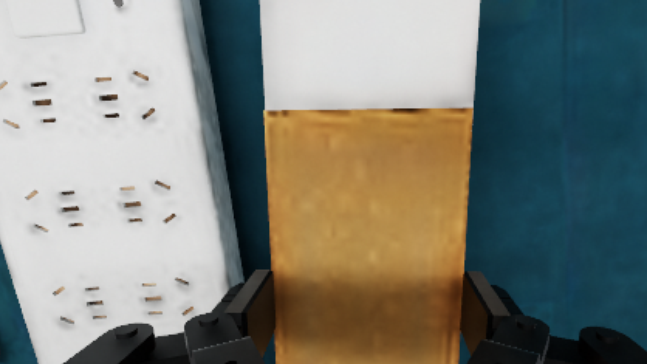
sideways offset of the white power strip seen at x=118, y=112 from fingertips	96 mm left
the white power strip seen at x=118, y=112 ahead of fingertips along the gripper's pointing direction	19 mm
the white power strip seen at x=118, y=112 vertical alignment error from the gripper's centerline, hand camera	66 mm up
